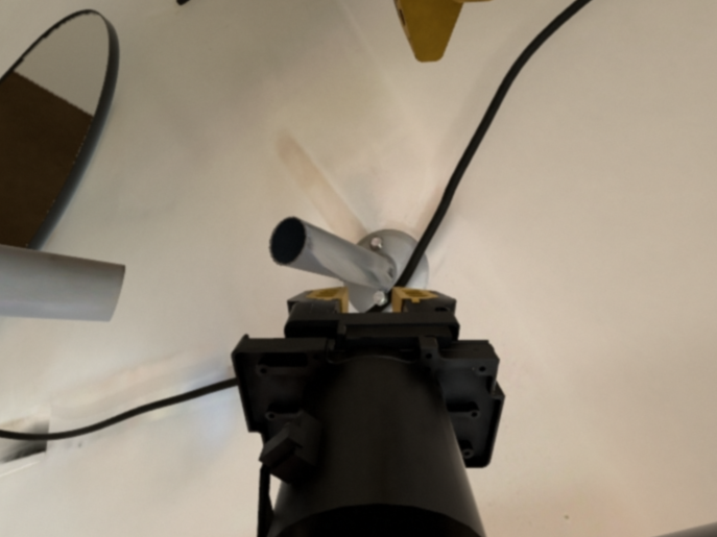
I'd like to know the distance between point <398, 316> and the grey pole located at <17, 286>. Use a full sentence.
As the crow flies, point <398, 316> to the grey pole located at <17, 286> is 6.3 inches.
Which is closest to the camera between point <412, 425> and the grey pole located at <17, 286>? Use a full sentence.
Of point <412, 425> and the grey pole located at <17, 286>, the camera is closer to point <412, 425>.
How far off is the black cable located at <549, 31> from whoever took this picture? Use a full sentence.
The range from the camera to the black cable located at <549, 31> is 8.0 inches.
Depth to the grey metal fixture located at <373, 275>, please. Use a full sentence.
The distance from the camera to the grey metal fixture located at <373, 275> is 7.7 inches.
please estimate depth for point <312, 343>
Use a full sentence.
Looking through the camera, point <312, 343> is about 4.1 inches away.
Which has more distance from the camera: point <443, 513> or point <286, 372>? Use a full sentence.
Of the pair point <286, 372> and point <443, 513>, the one farther out is point <286, 372>.
